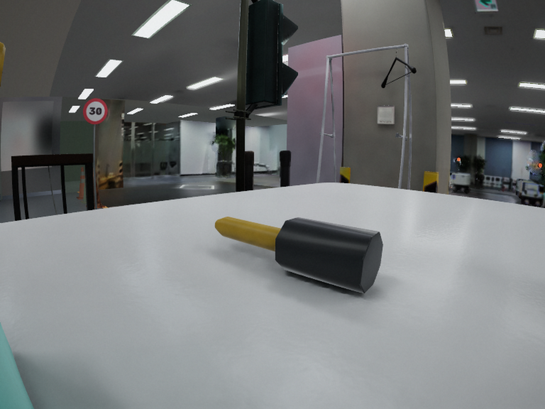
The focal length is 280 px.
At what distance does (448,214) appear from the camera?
0.592ft

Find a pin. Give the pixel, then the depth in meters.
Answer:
(297, 253), 0.078 meters

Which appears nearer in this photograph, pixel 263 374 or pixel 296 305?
pixel 263 374

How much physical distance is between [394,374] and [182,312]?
0.156ft

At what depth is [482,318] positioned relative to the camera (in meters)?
0.052

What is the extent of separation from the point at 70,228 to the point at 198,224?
7.2 centimetres

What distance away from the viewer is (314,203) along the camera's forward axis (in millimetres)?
217

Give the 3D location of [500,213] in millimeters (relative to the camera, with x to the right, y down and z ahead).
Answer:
(192, 7, 184)

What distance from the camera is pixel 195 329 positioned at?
2.16 inches

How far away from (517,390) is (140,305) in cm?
8.3

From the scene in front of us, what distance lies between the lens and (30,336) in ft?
0.133

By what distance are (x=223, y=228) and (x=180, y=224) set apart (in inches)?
2.02

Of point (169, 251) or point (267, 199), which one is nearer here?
point (169, 251)

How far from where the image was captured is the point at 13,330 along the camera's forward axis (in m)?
0.040

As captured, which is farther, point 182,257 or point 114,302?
point 182,257

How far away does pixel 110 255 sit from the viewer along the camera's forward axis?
9.3 cm

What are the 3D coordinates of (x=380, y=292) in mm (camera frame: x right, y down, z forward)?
(30, 24, 72)

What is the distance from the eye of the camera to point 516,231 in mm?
127
